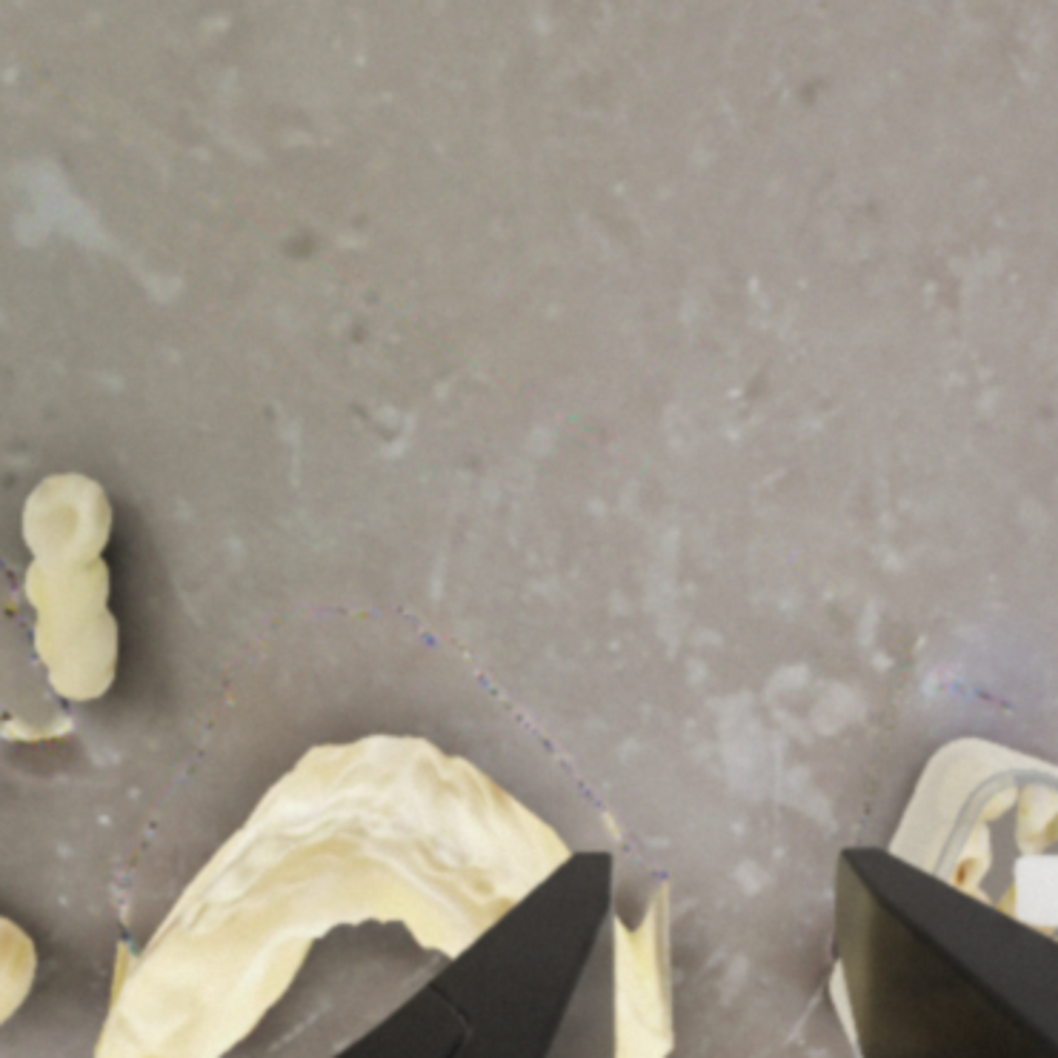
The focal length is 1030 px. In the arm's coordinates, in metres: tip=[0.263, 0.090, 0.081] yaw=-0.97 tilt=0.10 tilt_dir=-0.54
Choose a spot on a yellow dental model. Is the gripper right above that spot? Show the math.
Yellow dental model: pixel (390, 859)
Going straight down, the gripper lands at: (672, 766)
Gap right in the picture ≈ -0.037 m
Gap up in the picture ≈ -0.003 m
Picture right, in the arm's axes = (cos(yaw), sin(yaw)) = (cos(-0.97), sin(-0.97)) = (0.565, -0.825)
Picture up, in the arm's axes = (-sin(yaw), cos(yaw)) = (0.825, 0.565)
Move = gap right * picture right + gap up * picture up = -0.037 * (0.565, -0.825) + (-0.003) * (0.825, 0.565) = (-0.023, 0.029) m
Goal = tip + move = (0.263, 0.090) + (-0.023, 0.029) = (0.240, 0.119) m
Distance to move = sqrt((-0.023)^2 + 0.029^2) = 0.037 m
Lined up (within 0.02 m)? 0.037 >= 0.02, so no
